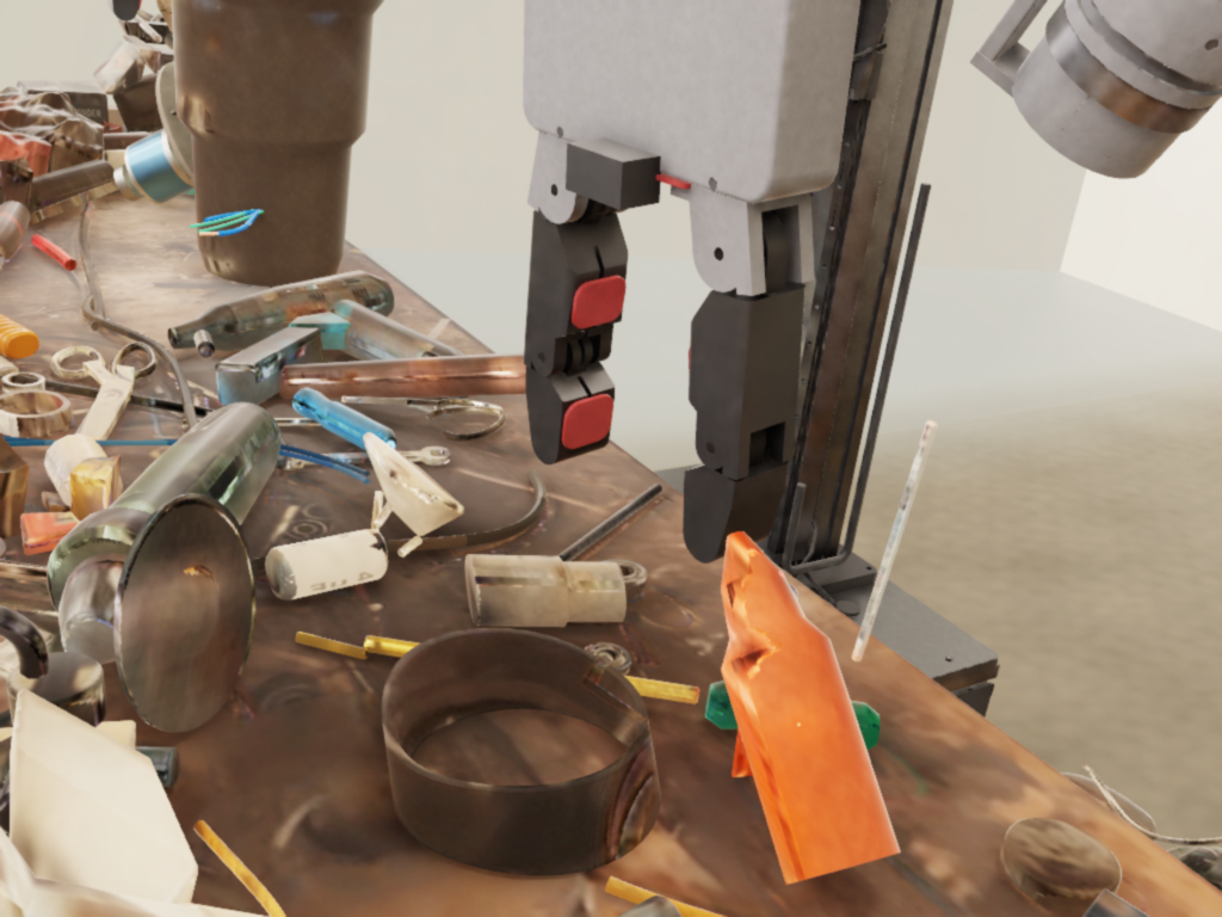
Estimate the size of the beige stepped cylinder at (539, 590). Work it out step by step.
Real size ≈ 8.3 cm
Edge pixels: (466, 589), (625, 593)
Size in pixels = √((625 - 466)² + (593 - 589)²) = 159 px
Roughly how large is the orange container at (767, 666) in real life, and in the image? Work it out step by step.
Real size ≈ 14.3 cm
Edge pixels: (726, 544), (835, 871)
Size in pixels = √((835 - 726)² + (871 - 544)²) = 345 px
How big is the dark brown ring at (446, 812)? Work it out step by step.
Real size ≈ 11.2 cm
Edge pixels: (389, 770), (650, 732)
Size in pixels = √((650 - 389)² + (770 - 732)²) = 264 px
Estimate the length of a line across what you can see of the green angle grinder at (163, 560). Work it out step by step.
Real size ≈ 8.9 cm
Edge pixels: (57, 545), (255, 573)
Size in pixels = √((255 - 57)² + (573 - 545)²) = 200 px
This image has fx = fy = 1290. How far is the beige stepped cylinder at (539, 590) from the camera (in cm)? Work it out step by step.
Distance from the camera = focal length × real size / size in pixels = 1290 × 8.3 / 159 = 67.3 cm
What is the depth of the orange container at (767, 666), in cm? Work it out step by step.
Distance from the camera = focal length × real size / size in pixels = 1290 × 14.3 / 345 = 53.5 cm
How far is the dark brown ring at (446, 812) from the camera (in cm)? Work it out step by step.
Distance from the camera = focal length × real size / size in pixels = 1290 × 11.2 / 264 = 54.7 cm
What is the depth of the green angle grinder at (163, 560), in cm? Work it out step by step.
Distance from the camera = focal length × real size / size in pixels = 1290 × 8.9 / 200 = 57.4 cm
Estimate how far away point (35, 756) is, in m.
0.367
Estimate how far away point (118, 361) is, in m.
0.942
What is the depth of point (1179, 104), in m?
0.532
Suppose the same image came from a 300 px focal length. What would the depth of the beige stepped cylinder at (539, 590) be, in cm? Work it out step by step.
Distance from the camera = focal length × real size / size in pixels = 300 × 8.3 / 159 = 15.7 cm
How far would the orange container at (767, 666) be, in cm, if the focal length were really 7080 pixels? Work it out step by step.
Distance from the camera = focal length × real size / size in pixels = 7080 × 14.3 / 345 = 293.5 cm
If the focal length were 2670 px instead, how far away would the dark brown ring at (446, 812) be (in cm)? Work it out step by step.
Distance from the camera = focal length × real size / size in pixels = 2670 × 11.2 / 264 = 113.3 cm
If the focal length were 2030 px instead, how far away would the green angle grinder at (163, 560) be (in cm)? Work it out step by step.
Distance from the camera = focal length × real size / size in pixels = 2030 × 8.9 / 200 = 90.3 cm
